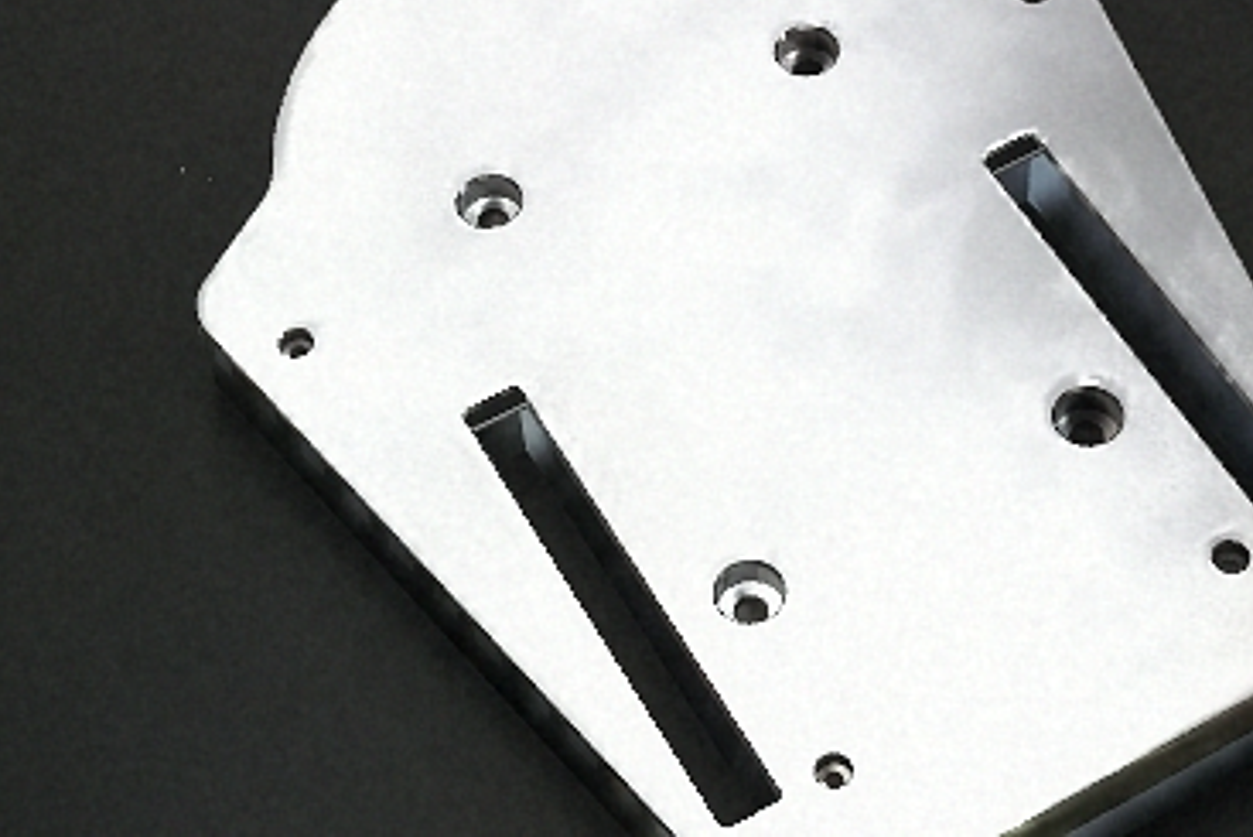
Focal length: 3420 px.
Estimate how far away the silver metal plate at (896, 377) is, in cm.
63.7
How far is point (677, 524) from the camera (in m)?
0.606
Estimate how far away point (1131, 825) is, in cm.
58.1
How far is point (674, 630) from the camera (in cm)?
59.3
